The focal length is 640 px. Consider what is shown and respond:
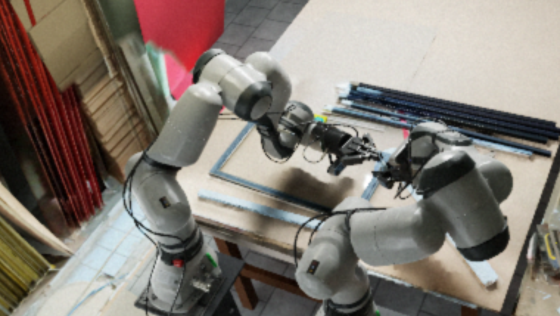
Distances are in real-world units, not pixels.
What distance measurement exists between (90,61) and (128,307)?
108.7 centimetres

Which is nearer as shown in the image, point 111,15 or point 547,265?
point 547,265

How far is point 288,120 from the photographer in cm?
190.0

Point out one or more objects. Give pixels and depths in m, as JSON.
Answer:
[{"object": "long shiny bar", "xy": [385, 121], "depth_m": 2.164}, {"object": "thin beige board", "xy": [385, 56], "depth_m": 2.408}]

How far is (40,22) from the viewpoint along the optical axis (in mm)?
2608

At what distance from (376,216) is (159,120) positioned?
2.103m

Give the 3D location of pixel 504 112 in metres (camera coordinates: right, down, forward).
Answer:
(0.740, -0.148, 2.076)

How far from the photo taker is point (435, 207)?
117.3 centimetres

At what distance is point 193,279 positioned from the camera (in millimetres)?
1768

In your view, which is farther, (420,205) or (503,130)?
(503,130)

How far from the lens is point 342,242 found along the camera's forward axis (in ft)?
4.481

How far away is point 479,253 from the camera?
1.168 metres

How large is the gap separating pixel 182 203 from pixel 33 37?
1.406 m

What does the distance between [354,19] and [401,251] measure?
1595mm

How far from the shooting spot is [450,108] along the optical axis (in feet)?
7.003

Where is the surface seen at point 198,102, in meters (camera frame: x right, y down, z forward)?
(-0.187, -0.128, 1.496)

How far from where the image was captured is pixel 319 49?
8.236ft

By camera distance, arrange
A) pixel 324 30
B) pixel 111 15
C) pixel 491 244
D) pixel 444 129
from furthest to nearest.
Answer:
pixel 111 15 > pixel 324 30 > pixel 444 129 > pixel 491 244
